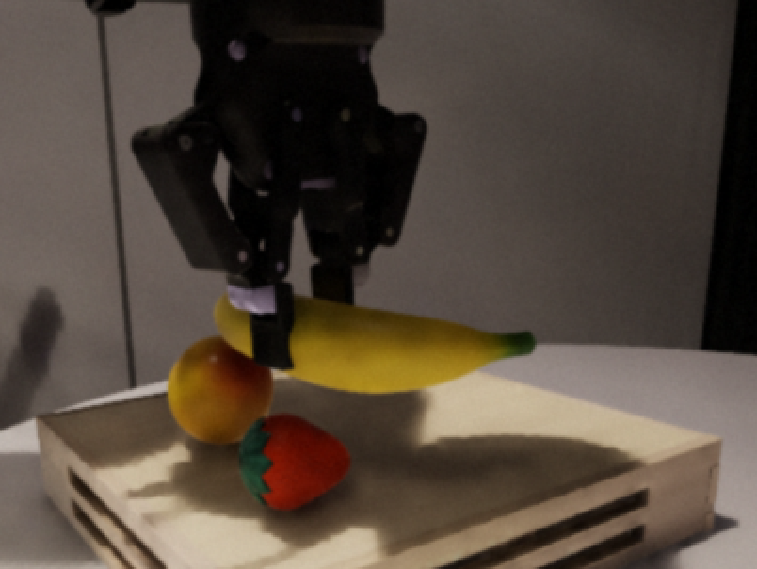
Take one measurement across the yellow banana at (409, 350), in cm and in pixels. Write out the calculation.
Real size: about 3.0 cm
Opposite edges: (403, 391), (415, 314)
Apparent size = sqrt((415 - 403)^2 + (391 - 314)^2) = 78 px
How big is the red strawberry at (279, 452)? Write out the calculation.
Real size: about 4.3 cm
Opposite edges: (252, 425), (321, 493)
Apparent size = sqrt((321 - 252)^2 + (493 - 425)^2) = 97 px
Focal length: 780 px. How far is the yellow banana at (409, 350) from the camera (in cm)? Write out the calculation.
Distance = focal length * real size / apparent size = 780 * 3.0 / 78 = 30.0 cm
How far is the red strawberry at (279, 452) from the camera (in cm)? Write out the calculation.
Distance = focal length * real size / apparent size = 780 * 4.3 / 97 = 34.6 cm
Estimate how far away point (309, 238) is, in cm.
34.6
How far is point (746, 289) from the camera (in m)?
1.319
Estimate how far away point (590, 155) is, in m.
1.266
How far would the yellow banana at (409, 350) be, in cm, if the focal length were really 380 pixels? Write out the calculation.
Distance = focal length * real size / apparent size = 380 * 3.0 / 78 = 14.6 cm
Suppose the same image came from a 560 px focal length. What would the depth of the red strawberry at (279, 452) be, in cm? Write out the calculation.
Distance = focal length * real size / apparent size = 560 * 4.3 / 97 = 24.8 cm
